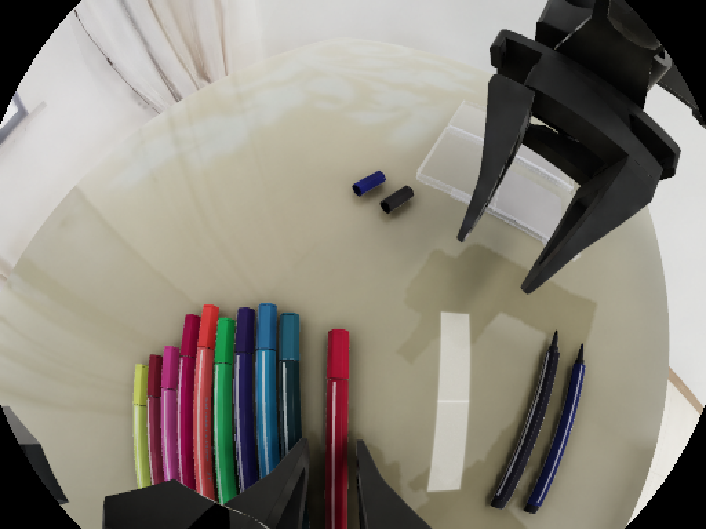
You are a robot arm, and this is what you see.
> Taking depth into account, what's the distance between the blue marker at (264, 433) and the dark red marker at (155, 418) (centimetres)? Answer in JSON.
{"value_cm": 7.2}
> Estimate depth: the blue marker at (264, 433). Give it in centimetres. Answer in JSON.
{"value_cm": 10.6}
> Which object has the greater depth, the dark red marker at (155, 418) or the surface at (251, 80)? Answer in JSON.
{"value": "surface at (251, 80)"}
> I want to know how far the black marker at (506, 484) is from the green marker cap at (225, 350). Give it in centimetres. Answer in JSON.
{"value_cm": 17.4}
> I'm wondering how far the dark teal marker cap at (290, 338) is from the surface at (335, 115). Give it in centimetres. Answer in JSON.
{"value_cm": 25.1}
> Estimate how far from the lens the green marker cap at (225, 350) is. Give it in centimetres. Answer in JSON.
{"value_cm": 12.7}
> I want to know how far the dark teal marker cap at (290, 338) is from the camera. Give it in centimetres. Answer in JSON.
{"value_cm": 13.1}
